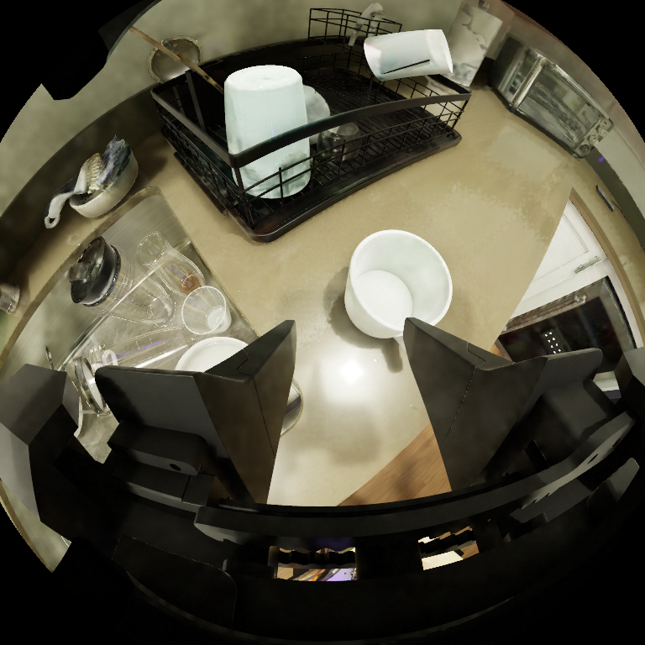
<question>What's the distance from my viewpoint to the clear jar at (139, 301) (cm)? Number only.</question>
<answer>30.8</answer>
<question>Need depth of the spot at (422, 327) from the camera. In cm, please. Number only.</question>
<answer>9.2</answer>
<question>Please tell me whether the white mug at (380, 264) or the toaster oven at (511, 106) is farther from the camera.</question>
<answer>toaster oven</answer>
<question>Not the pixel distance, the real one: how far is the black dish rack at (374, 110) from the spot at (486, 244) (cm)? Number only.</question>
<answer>23.5</answer>
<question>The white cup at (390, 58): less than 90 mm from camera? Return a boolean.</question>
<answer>False</answer>
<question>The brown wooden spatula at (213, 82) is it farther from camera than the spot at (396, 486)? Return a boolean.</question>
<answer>False</answer>
